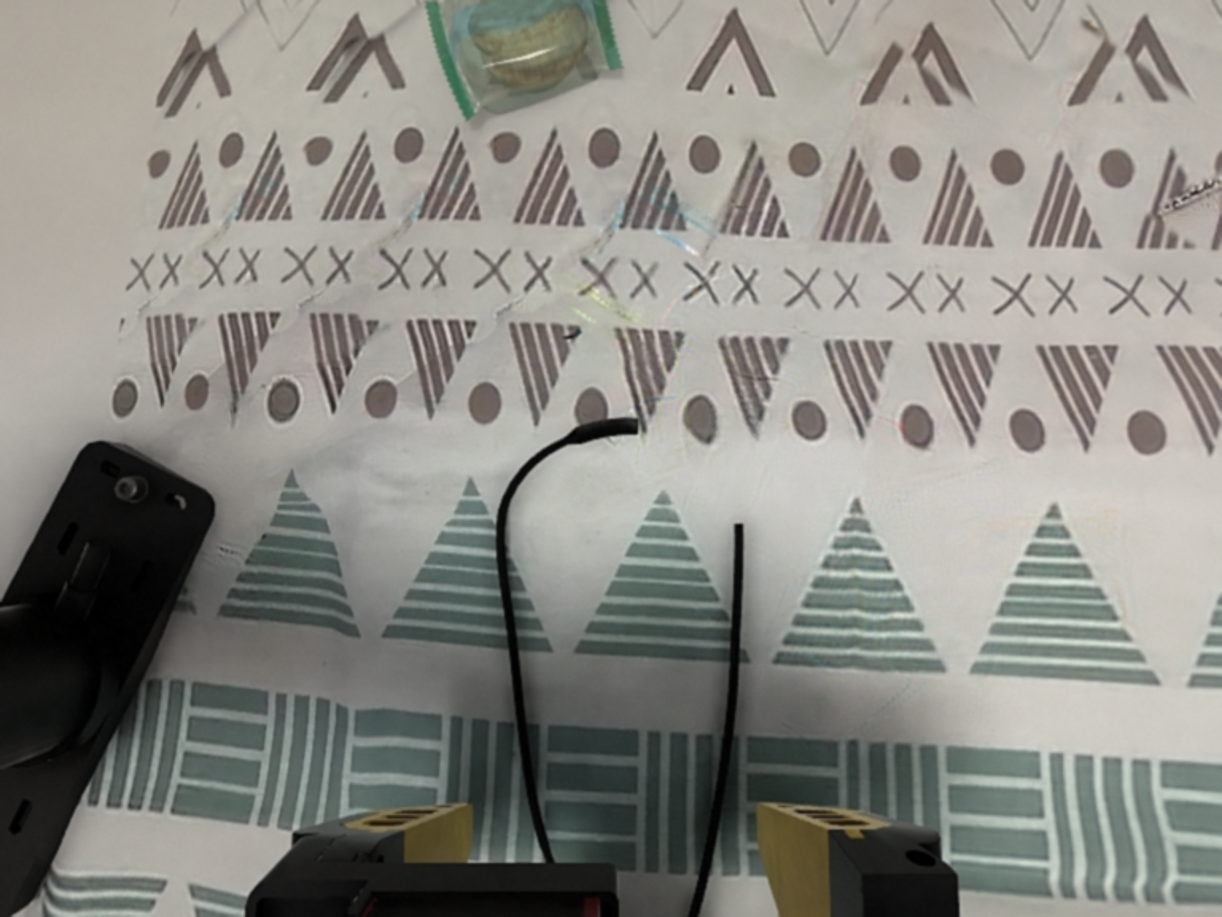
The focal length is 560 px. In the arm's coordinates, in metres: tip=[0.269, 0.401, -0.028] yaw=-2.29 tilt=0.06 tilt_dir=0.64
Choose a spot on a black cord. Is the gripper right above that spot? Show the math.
Black cord: pixel (629, 422)
Where the gripper would land: (620, 767)
Gap right in the picture ≈ 0.004 m
Gap up in the picture ≈ 0.141 m
Picture right, in the arm's axes = (cos(yaw), sin(yaw)) = (cos(-2.29), sin(-2.29)) = (-0.659, -0.752)
Picture up, in the arm's axes = (-sin(yaw), cos(yaw)) = (0.752, -0.659)
Move = gap right × picture right + gap up × picture up = 0.004 × (-0.659, -0.752) + 0.141 × (0.752, -0.659) = (0.103, -0.096) m
Goal = tip + move = (0.269, 0.401) + (0.103, -0.096) = (0.372, 0.305) m
Length of the move = √(0.103² + (-0.096)²) = 0.141 m
Lined up (within 0.02 m)? 0.141 ≥ 0.02, so no
